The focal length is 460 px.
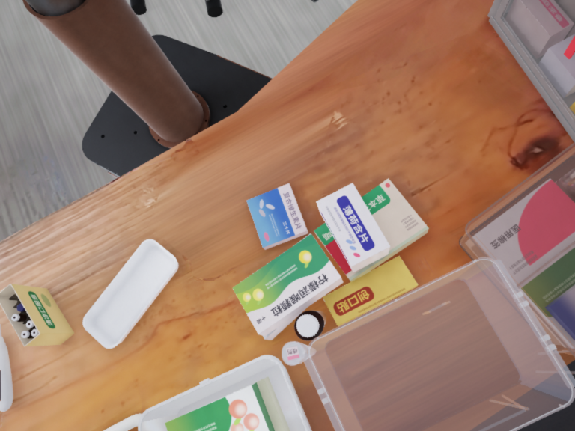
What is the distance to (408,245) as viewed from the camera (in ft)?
2.41

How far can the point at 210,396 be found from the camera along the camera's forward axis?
73.2cm

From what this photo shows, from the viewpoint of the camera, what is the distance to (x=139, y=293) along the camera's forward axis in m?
0.79

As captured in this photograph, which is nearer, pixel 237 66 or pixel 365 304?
pixel 365 304

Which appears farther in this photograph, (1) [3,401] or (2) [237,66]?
(2) [237,66]

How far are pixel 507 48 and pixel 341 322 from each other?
0.54 m

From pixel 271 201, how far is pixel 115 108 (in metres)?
0.91

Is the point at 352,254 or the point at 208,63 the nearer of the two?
the point at 352,254

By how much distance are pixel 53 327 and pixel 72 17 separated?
1.786ft

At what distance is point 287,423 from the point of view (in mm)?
702

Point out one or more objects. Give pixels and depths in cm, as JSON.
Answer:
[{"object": "flat blue medicine box", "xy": [284, 215], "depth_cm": 76.4}, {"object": "green white medicine box", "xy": [266, 385], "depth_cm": 69.0}, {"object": "small white tray", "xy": [138, 290], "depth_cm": 79.3}, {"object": "yellow medicine box", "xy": [366, 293], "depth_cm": 71.1}]

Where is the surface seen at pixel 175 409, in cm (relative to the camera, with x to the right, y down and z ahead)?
(-17.3, 30.1, 71.9)

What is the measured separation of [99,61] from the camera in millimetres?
965

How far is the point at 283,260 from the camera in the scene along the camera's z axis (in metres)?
0.68

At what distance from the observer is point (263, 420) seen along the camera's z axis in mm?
649

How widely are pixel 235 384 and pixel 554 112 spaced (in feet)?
2.20

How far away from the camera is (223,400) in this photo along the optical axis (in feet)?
2.18

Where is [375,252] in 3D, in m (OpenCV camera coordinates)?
(0.121, 0.051, 0.638)
